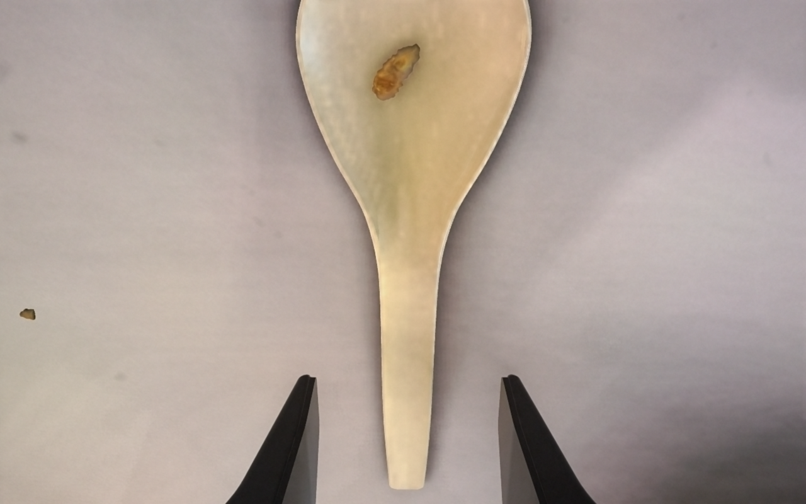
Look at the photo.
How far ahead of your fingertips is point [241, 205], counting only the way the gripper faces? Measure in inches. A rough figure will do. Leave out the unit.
1
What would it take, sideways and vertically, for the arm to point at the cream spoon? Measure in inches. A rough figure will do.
left: 0, then up: 2
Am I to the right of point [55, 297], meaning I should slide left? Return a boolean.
True
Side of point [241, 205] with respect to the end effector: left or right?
left
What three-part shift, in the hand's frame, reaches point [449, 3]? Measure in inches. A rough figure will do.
right: 0, then up: 3, then forward: 0
